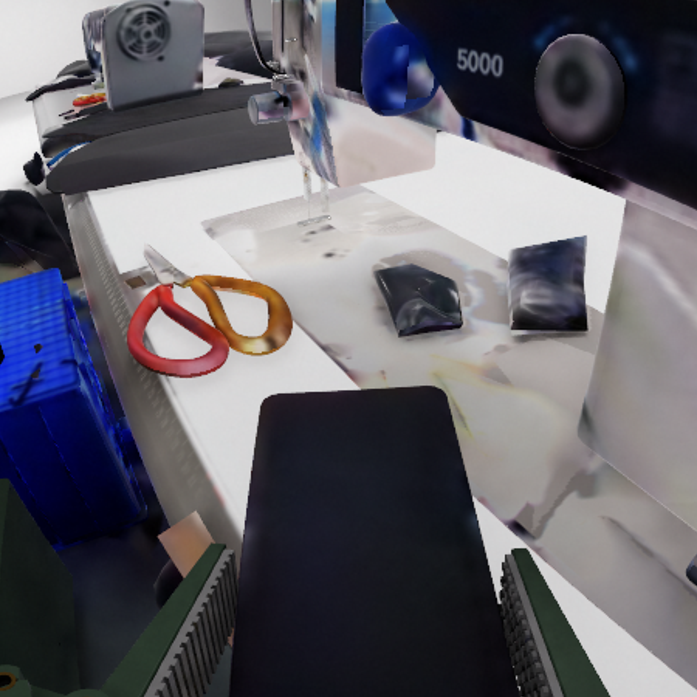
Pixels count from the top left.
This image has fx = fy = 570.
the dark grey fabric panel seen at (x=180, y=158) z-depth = 68.3 cm.
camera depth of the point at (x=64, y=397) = 88.4 cm.
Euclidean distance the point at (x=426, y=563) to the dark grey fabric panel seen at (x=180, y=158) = 64.9 cm.
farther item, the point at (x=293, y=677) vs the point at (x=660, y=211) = The point at (x=660, y=211).
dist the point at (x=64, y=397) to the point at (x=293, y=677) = 88.2 cm.
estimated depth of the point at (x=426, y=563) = 16.5 cm.
